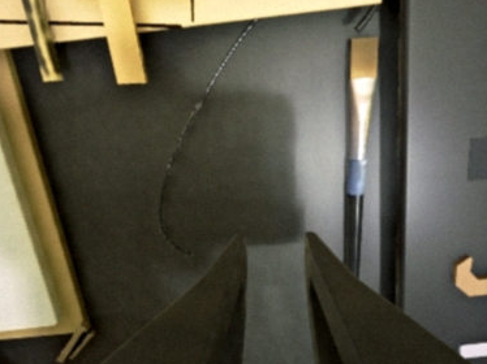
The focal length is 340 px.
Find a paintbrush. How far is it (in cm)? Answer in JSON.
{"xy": [369, 57], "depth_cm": 14.2}
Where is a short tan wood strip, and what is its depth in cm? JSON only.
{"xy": [123, 34], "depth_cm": 12.6}
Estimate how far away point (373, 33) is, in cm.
14.5
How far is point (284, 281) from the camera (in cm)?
17.7
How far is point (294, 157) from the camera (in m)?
0.159
